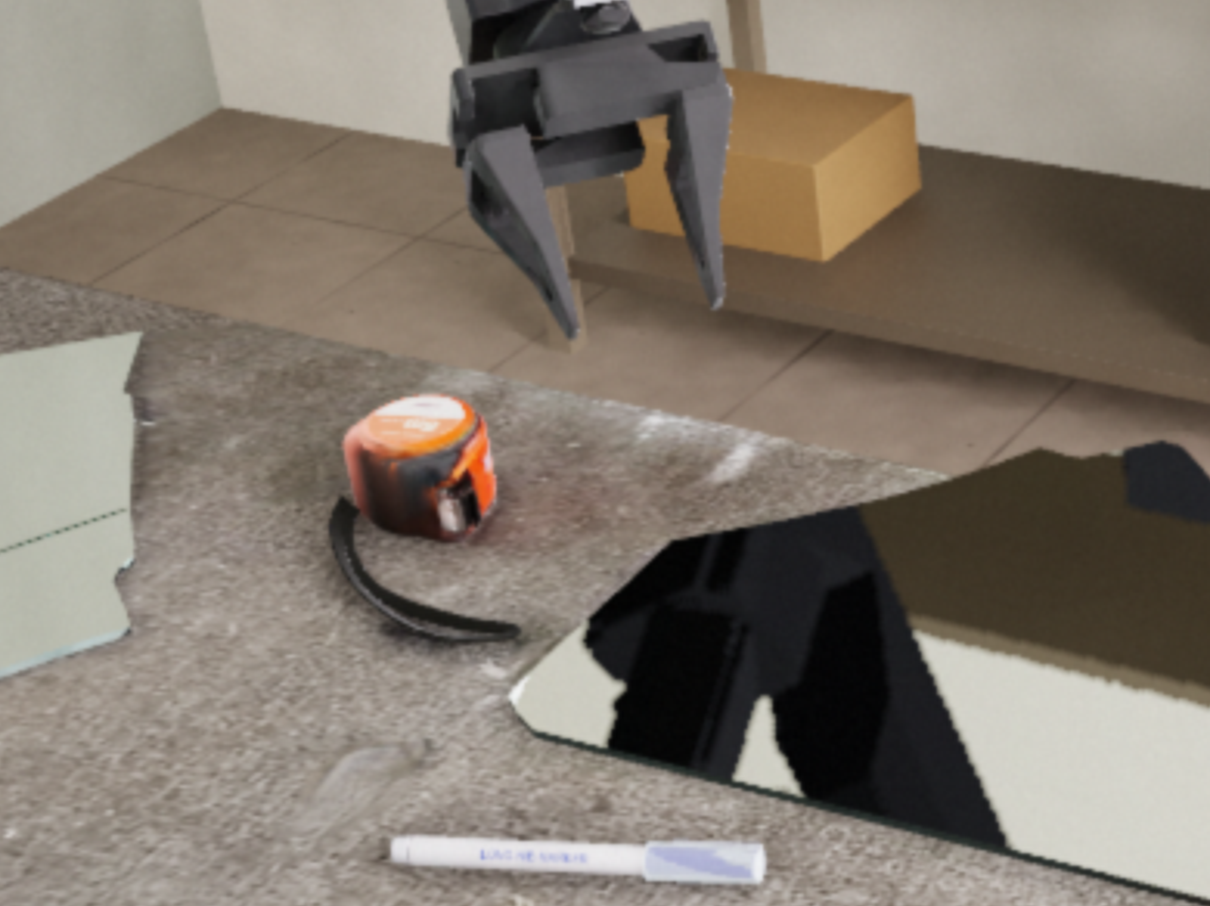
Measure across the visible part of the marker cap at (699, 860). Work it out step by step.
True size ≈ 4.3 cm
Edge pixels: (642, 859), (763, 863)
Size in the image = sqrt((763 - 642)^2 + (863 - 859)^2) = 121 px
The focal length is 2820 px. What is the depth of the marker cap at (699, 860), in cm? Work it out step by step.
Distance = focal length * true size / size in the image = 2820 * 4.3 / 121 = 100.2 cm
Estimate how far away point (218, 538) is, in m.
1.224
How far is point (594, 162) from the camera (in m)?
1.106
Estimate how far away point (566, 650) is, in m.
1.115
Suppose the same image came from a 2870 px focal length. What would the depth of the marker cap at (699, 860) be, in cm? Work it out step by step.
Distance = focal length * true size / size in the image = 2870 * 4.3 / 121 = 102.0 cm
